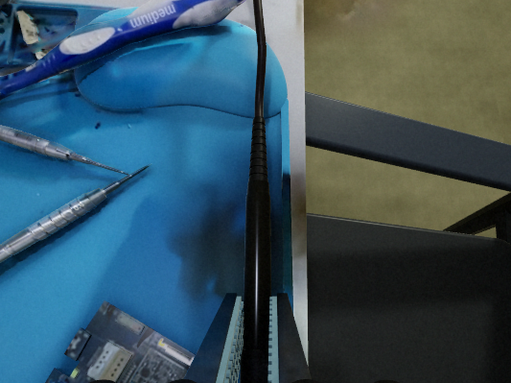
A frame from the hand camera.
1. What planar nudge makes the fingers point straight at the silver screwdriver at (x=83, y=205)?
Left 9.0 centimetres, up 4.5 centimetres
